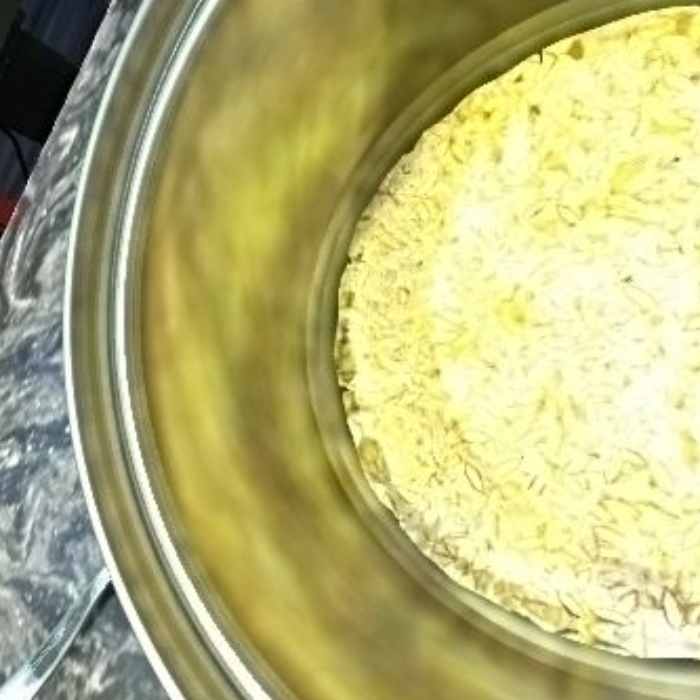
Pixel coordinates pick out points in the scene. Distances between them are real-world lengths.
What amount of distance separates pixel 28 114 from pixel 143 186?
0.459 meters

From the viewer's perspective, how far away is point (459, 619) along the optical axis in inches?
5.41

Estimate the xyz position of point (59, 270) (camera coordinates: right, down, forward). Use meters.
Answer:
(-0.138, -0.038, 0.258)

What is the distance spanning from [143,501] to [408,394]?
0.274ft

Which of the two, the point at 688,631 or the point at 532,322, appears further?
the point at 532,322

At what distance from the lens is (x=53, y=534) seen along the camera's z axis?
0.235m

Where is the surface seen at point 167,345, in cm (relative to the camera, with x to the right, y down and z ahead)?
(-3.8, -0.1, 11.6)

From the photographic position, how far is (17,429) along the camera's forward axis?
255 mm

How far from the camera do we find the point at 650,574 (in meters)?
0.135

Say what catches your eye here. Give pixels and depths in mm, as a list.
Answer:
- silver fork [24, 690]: 225 mm

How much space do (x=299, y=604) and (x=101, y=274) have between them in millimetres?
73

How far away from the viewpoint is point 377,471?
16.4 centimetres

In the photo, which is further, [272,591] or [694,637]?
[694,637]

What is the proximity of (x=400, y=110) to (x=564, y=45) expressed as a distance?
0.142 feet

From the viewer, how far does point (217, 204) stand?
0.130m

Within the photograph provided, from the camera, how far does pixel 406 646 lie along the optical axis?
0.376 feet

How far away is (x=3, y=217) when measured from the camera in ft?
5.720
